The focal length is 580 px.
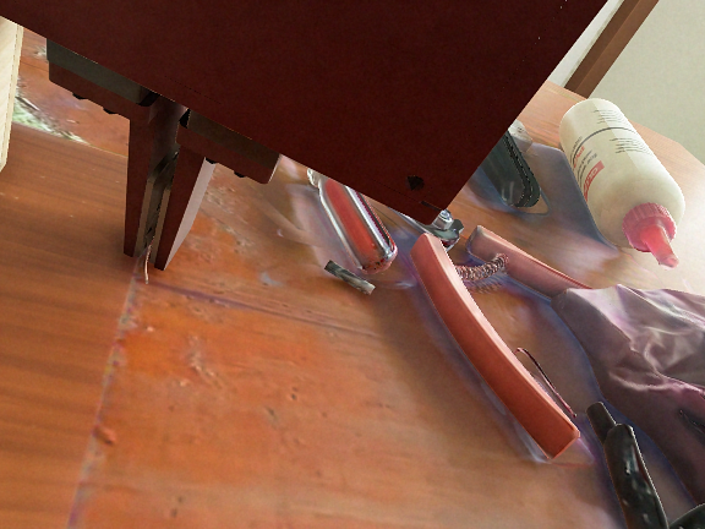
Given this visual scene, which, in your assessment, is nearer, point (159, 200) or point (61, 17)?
point (61, 17)

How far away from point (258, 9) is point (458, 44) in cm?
3.9

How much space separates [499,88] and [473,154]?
0.016m

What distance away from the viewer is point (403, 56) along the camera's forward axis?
114mm

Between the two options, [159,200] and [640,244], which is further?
[640,244]

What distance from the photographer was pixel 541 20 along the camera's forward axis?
102 millimetres

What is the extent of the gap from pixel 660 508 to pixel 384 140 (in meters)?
0.162

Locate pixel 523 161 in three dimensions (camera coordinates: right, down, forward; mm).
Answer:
(119, -72, 407)

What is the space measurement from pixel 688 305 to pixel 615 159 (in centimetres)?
16.3

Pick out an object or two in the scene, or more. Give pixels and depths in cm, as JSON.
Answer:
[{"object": "red handled screwdriver", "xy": [349, 208], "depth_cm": 25.4}, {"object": "pruning shears", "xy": [433, 236], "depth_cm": 27.4}, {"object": "white glue bottle", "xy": [624, 180], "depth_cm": 39.6}]

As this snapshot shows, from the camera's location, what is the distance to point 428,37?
4.31 inches

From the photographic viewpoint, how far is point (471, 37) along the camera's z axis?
4.24 inches

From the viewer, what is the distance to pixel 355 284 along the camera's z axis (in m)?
0.239

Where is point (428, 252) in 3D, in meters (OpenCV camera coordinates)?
(0.035, -0.005, 0.265)

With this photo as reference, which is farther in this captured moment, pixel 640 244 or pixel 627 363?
pixel 640 244

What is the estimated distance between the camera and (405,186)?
0.136 metres

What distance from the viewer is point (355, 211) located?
25.4cm

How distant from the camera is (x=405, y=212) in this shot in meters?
0.142
